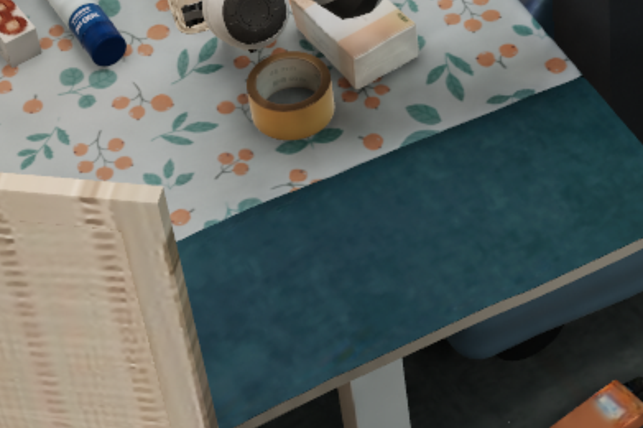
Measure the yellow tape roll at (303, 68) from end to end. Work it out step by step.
True span ~ 10.8 cm
Edges: (283, 52), (298, 139)
Apparent span = sqrt((298 - 283)**2 + (139 - 52)**2) = 88 px
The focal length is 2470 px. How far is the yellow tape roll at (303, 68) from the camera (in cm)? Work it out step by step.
Distance = focal length * true span / apparent span = 2470 * 10.8 / 88 = 303.1 cm
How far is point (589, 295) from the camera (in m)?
3.459
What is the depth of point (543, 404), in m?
3.513
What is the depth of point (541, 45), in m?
2.926
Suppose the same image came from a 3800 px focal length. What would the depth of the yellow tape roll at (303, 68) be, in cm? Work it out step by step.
Distance = focal length * true span / apparent span = 3800 * 10.8 / 88 = 466.4 cm
